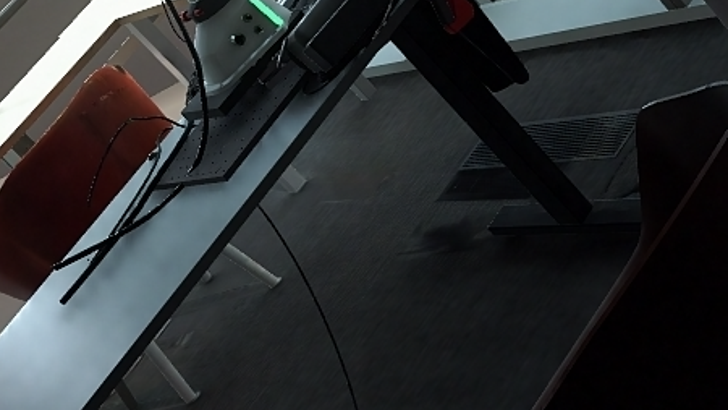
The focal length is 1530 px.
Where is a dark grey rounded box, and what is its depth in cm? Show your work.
Location: (337, 15)
Edges: (316, 1), (367, 43)
Span in the image = √((367 - 316)² + (43 - 1)²) = 66 px
Real span ≈ 11.2 cm
Distance from the camera = focal length × real span / span in the image = 1530 × 11.2 / 66 = 259.6 cm
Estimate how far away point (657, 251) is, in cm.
145.7
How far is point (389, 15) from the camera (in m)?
2.650
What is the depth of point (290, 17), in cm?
281.4
